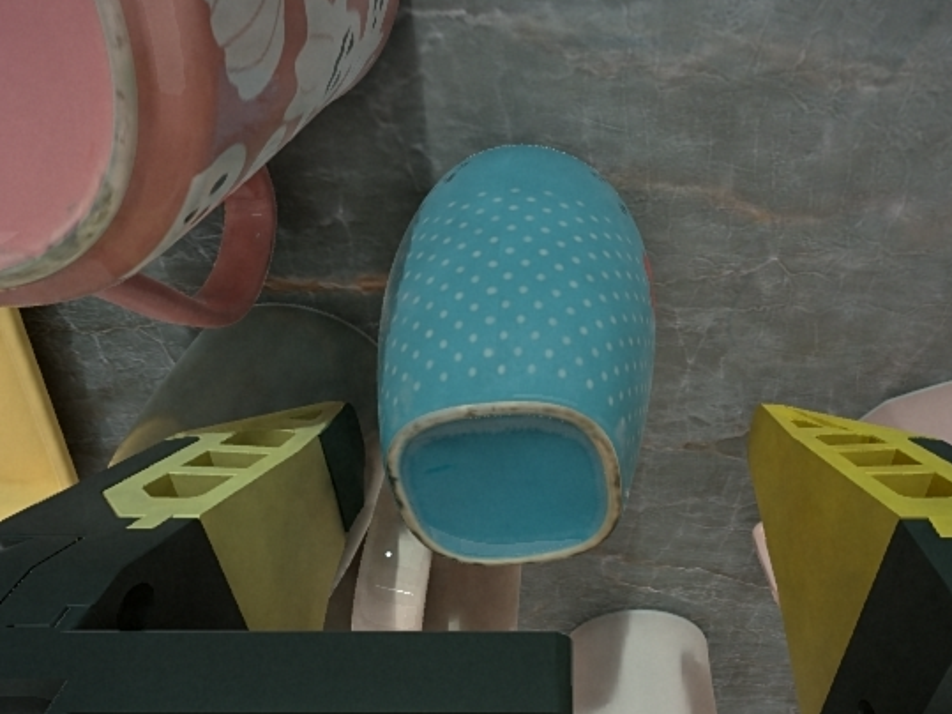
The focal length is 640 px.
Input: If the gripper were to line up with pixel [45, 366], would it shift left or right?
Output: left
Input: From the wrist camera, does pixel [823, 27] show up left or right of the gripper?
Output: right
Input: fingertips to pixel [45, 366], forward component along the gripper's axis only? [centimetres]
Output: about 8.6 centimetres
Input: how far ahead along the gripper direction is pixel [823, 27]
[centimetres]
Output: about 7.9 centimetres
